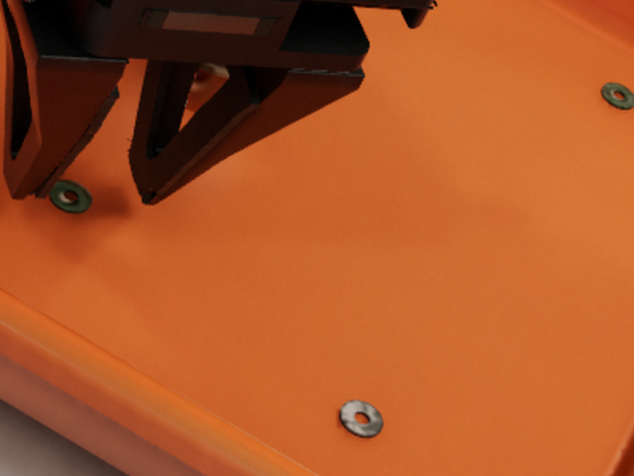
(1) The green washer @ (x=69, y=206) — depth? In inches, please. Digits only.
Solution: 22.1
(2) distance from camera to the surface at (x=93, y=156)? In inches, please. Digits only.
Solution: 22.8
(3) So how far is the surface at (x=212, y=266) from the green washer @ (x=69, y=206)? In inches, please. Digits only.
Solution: 1.6
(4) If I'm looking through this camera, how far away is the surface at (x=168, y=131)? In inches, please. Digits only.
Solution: 22.0
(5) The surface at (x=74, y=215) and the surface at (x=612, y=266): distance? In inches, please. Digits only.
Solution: 6.2
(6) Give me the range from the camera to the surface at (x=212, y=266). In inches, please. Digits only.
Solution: 22.3
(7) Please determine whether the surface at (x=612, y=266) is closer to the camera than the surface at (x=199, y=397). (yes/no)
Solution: No
